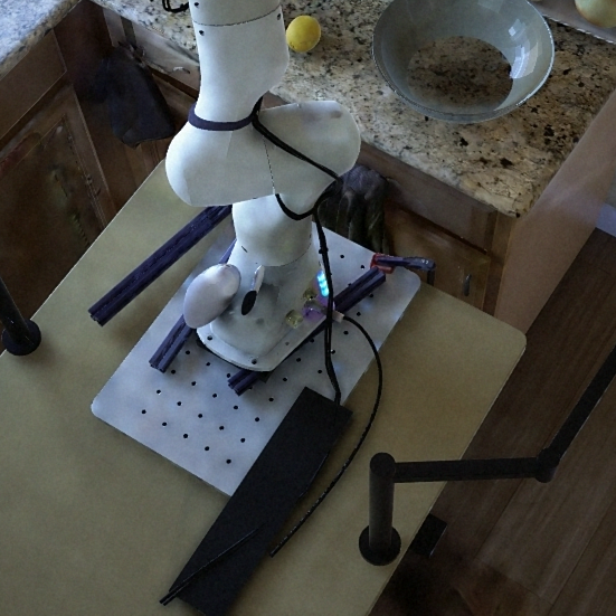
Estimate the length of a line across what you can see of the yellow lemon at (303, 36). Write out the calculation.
Physical size ≈ 6.1 cm
Edge pixels: (303, 15), (303, 52)
Size in pixels = 52 − 15 = 37 px
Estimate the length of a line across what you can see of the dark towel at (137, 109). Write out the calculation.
Physical size ≈ 19.6 cm
Edge pixels: (101, 62), (160, 139)
Size in pixels = √((160 − 101)² + (139 − 62)²) = 97 px
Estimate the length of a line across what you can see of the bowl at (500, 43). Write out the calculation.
Physical size ≈ 29.4 cm
Edge pixels: (372, 50), (554, 50)
Size in pixels = 554 − 372 = 182 px
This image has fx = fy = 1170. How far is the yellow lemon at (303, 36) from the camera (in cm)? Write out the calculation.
Depth = focal length × physical size ÷ size in pixels = 1170 × 6.1 ÷ 37 = 192.9 cm
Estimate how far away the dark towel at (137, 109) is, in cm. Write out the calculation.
Depth = focal length × physical size ÷ size in pixels = 1170 × 19.6 ÷ 97 = 236.4 cm
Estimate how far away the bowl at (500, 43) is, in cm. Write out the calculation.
Depth = focal length × physical size ÷ size in pixels = 1170 × 29.4 ÷ 182 = 189.0 cm
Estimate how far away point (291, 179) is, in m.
1.500
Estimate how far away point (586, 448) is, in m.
2.609
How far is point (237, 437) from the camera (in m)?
1.715
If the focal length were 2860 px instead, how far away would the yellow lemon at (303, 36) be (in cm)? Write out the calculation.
Depth = focal length × physical size ÷ size in pixels = 2860 × 6.1 ÷ 37 = 471.5 cm
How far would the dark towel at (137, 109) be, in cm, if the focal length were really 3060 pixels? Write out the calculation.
Depth = focal length × physical size ÷ size in pixels = 3060 × 19.6 ÷ 97 = 618.3 cm
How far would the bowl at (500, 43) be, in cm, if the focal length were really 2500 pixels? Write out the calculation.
Depth = focal length × physical size ÷ size in pixels = 2500 × 29.4 ÷ 182 = 403.8 cm
